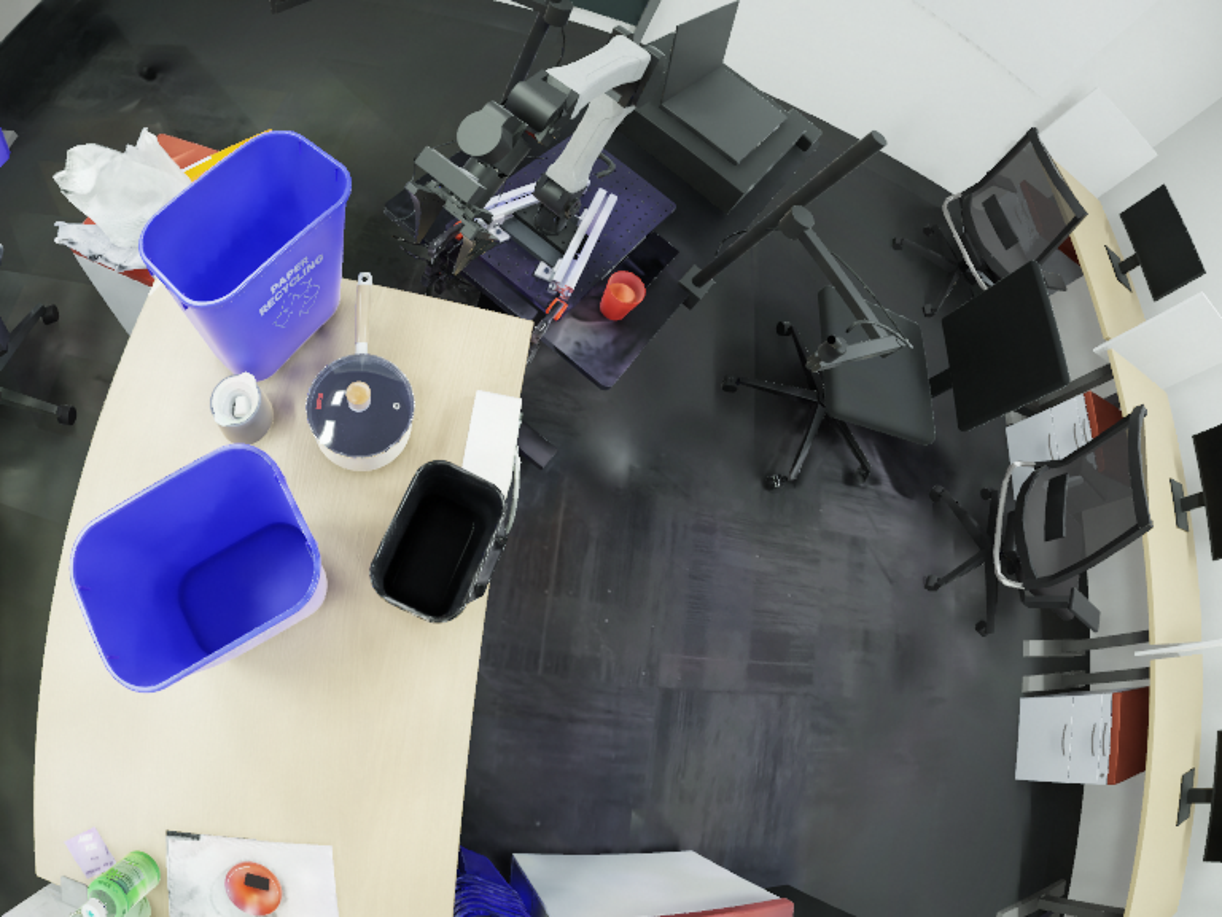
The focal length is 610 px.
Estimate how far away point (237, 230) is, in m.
0.78
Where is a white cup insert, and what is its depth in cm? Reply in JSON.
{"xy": [237, 387], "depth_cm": 81.6}
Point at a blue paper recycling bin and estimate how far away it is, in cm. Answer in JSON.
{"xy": [268, 282], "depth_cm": 68.4}
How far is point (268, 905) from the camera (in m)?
0.64
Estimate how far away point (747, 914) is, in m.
1.05
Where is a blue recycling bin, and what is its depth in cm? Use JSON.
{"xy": [185, 615], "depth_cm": 74.4}
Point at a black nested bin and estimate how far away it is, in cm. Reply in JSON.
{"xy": [420, 545], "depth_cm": 86.1}
